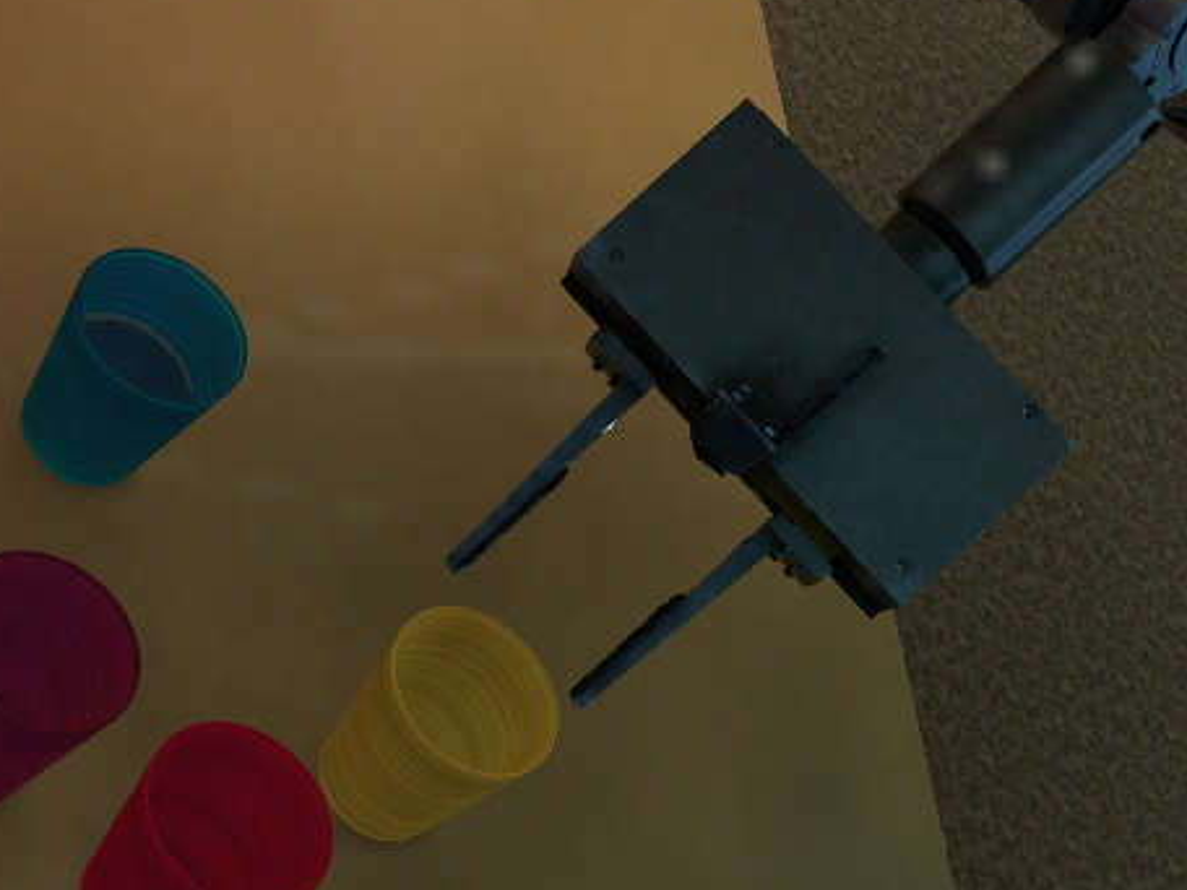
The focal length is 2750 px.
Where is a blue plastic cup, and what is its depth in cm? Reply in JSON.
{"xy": [84, 409], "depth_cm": 109.4}
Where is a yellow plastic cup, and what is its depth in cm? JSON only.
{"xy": [462, 745], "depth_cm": 113.0}
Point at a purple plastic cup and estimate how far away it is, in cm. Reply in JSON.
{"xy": [40, 638], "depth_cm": 103.1}
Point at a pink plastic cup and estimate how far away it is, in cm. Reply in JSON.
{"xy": [222, 841], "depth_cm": 104.2}
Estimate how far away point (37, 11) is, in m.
1.28
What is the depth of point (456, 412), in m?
1.28
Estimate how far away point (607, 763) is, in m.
1.21
